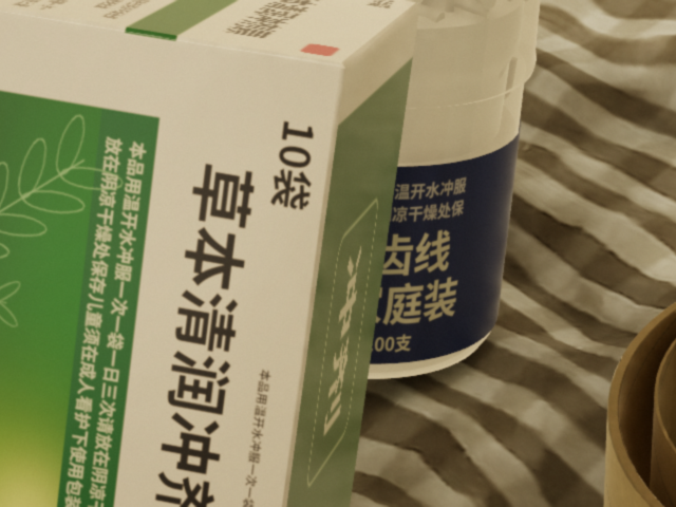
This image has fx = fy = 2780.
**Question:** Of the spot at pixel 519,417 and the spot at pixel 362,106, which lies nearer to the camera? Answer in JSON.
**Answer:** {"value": "spot at pixel 362,106"}

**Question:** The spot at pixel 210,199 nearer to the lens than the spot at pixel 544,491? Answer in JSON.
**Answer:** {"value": true}

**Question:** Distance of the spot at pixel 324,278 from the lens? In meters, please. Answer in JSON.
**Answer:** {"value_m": 0.404}

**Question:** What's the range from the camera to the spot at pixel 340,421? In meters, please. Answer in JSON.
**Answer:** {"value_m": 0.445}

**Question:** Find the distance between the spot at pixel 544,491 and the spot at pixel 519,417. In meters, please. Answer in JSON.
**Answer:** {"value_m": 0.018}

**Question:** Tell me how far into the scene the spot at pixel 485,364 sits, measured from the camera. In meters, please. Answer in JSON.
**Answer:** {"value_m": 0.548}

